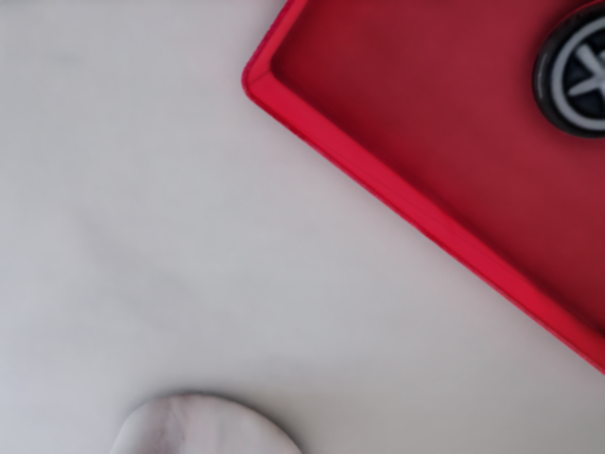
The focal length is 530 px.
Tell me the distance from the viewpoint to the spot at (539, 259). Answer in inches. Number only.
8.6
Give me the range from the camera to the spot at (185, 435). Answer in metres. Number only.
0.267
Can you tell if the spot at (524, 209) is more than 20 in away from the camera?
no
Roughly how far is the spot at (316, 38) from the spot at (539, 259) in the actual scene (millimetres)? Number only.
126
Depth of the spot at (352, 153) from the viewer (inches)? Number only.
7.8
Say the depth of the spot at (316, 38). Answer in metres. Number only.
0.197
